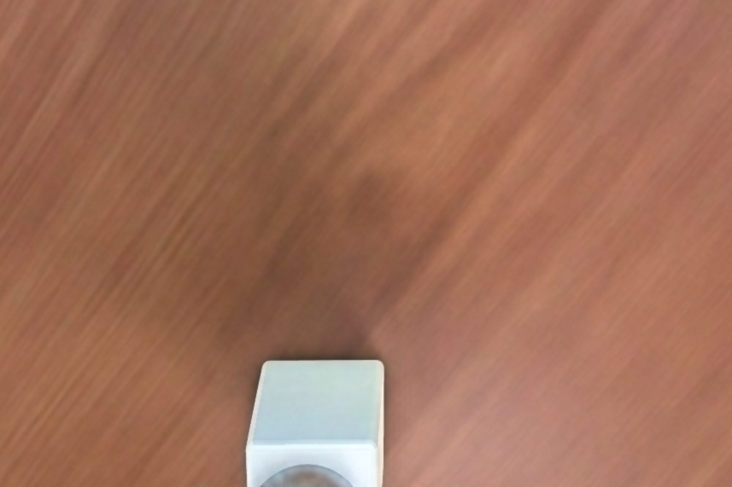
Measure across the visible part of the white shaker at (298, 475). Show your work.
Actual size ≈ 3.1 cm
Edge pixels: (247, 474), (382, 479)
Size in pixels = sqrt((382 - 247)^2 + (479 - 474)^2) = 135 px
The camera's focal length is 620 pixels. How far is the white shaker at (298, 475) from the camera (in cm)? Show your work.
Depth = focal length * actual size / size in pixels = 620 * 3.1 / 135 = 14.2 cm
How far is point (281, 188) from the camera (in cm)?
18.0
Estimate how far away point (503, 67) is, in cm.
17.5
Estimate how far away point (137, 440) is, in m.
0.193
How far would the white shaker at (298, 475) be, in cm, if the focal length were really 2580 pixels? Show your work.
Depth = focal length * actual size / size in pixels = 2580 * 3.1 / 135 = 59.2 cm
